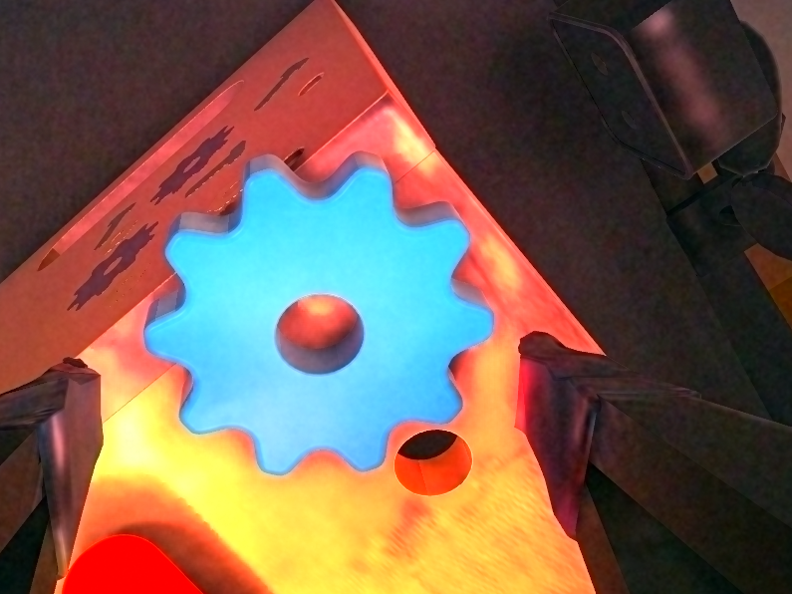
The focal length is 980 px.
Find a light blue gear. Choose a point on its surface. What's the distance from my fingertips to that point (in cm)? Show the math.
Where the fingertips would meet: pixel (308, 369), depth ≈ 15.3 cm
Light blue gear: pixel (252, 394), depth ≈ 15.5 cm
Ahead = object depth − fingertip depth = 15.5 − 15.3 = 0.2 cm
Right of the fingertips ≈ -0.9 cm
Down from the fingertips ≈ 0.4 cm
Distance = √(ahead² + right² + down²) = √(0.2² + (-0.9)² + 0.4²) = 1.0 cm
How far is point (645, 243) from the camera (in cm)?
29.5
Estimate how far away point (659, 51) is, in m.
0.22
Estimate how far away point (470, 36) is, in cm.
26.8
